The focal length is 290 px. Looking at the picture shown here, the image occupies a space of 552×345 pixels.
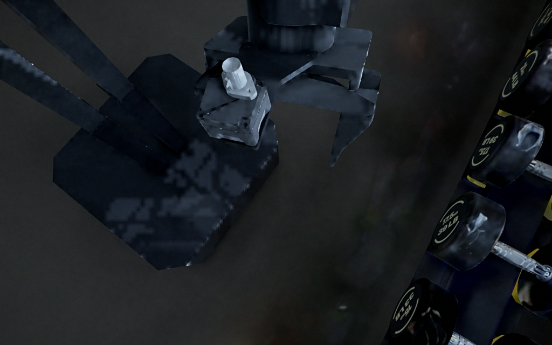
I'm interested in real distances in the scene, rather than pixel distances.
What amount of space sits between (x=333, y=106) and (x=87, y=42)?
1.738 ft

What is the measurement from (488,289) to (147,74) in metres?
1.24

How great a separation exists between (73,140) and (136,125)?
0.22 m

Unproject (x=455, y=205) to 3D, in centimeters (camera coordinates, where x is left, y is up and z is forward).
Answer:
(-44.1, -8.1, 72.0)

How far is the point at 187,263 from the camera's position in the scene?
90.7 centimetres

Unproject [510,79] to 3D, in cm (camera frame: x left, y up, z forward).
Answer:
(-66.7, 26.4, 83.4)

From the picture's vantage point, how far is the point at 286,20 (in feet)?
0.51

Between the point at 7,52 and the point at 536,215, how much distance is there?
1147 millimetres

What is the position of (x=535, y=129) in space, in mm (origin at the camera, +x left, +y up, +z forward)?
(-589, 99, 666)

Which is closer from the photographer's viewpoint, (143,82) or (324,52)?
(324,52)

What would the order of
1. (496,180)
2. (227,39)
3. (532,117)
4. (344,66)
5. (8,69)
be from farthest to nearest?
1. (532,117)
2. (496,180)
3. (8,69)
4. (227,39)
5. (344,66)

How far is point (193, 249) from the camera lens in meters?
0.91

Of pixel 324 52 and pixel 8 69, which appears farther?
pixel 8 69

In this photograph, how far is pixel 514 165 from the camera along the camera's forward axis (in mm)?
665

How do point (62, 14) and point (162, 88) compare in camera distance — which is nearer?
point (62, 14)

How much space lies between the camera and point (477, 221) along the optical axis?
616 millimetres

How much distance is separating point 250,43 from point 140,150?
73.0cm

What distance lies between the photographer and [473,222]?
24.28 inches

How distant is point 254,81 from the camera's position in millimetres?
128

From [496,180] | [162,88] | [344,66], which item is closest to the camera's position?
[344,66]

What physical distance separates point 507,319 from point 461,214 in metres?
0.32

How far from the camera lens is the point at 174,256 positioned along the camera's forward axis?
90.9 centimetres

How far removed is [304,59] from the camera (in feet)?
0.55
